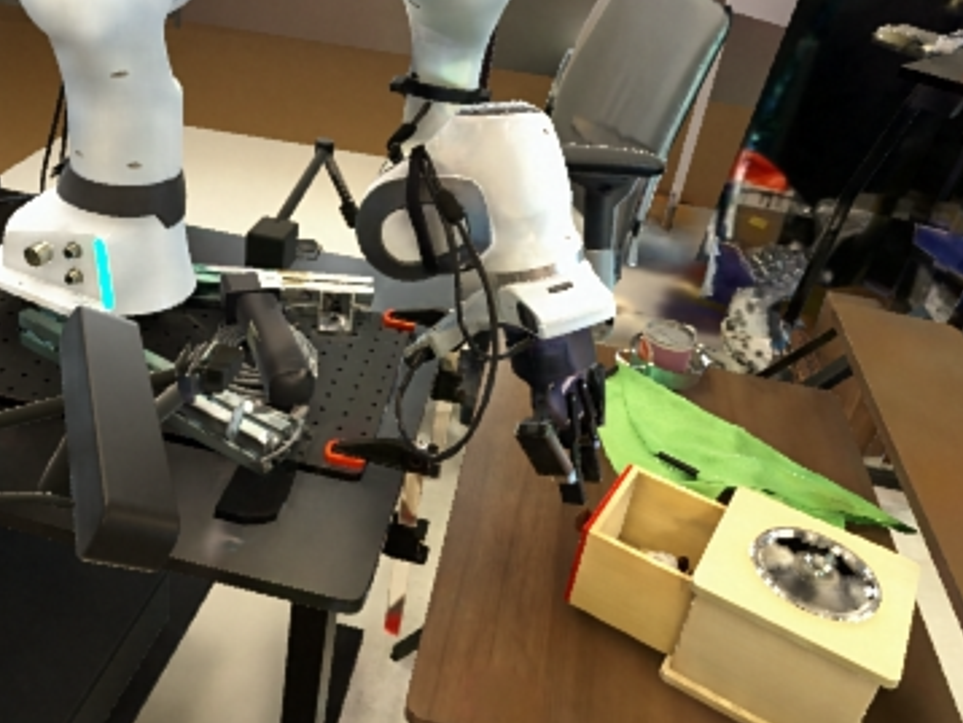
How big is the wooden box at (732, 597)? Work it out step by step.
Physical span ≈ 27.2 cm
Edge pixels: (576, 519), (897, 679)
Apparent span = √((897 − 576)² + (679 − 519)²) = 359 px
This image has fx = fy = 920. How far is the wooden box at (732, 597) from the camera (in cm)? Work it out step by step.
Distance from the camera = focal length × physical span ÷ apparent span = 920 × 27.2 ÷ 359 = 69.7 cm
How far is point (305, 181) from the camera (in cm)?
125.4
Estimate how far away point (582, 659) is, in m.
0.773
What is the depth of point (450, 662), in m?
0.756
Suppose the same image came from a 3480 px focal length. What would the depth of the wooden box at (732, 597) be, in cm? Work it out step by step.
Distance from the camera = focal length × physical span ÷ apparent span = 3480 × 27.2 ÷ 359 = 263.7 cm
